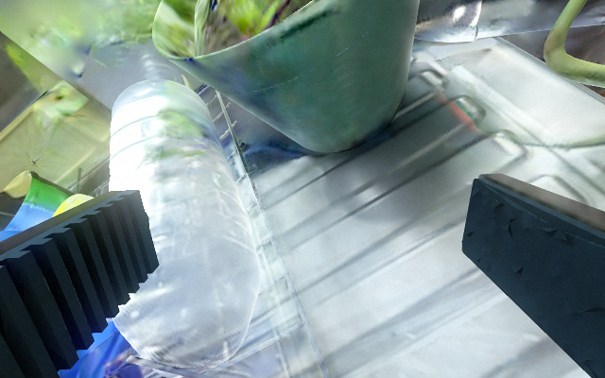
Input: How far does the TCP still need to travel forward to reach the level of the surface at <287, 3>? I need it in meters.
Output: About 0.054 m.
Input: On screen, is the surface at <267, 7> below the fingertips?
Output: No.
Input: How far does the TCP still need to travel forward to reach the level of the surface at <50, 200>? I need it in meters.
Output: About 0.163 m.
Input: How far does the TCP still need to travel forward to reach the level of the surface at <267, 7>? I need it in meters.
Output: About 0.057 m.
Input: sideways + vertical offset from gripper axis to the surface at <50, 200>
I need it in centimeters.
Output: It's 23.7 cm left and 5.9 cm down.
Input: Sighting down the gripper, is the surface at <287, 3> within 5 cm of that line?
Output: No
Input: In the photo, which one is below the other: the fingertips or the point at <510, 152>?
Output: In the photo, the fingertips are below the point at <510, 152>.
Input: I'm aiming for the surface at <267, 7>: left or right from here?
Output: Should be left.
